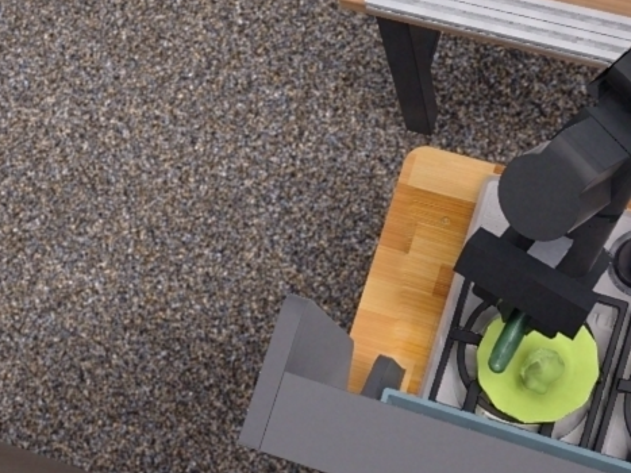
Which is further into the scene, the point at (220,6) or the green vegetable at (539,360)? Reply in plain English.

The more distant is the point at (220,6).

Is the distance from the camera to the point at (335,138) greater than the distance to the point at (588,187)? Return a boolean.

True

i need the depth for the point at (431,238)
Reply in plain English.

It's 1.1 m away.

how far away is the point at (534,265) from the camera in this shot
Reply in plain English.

Somewhere near 0.8 m.

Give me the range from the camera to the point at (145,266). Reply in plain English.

Maybe 1.7 m.

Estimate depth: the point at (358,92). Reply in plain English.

I'd say 1.7 m.

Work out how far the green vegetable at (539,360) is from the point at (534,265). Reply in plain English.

0.2 m or so.

